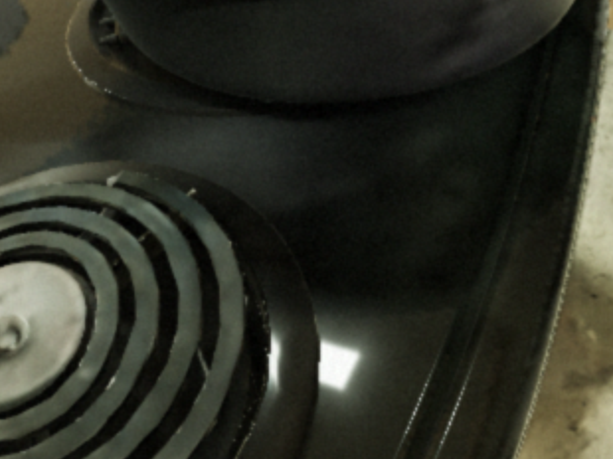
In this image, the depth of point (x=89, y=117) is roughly 10.5 inches.
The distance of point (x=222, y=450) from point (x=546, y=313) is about 3.7 inches.
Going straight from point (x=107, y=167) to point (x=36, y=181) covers 1.2 inches.
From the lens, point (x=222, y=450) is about 6.9 inches away.
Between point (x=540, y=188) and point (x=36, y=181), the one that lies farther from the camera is point (x=36, y=181).
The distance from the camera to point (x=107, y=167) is 9.2 inches.
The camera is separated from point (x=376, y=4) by 6.7 inches.
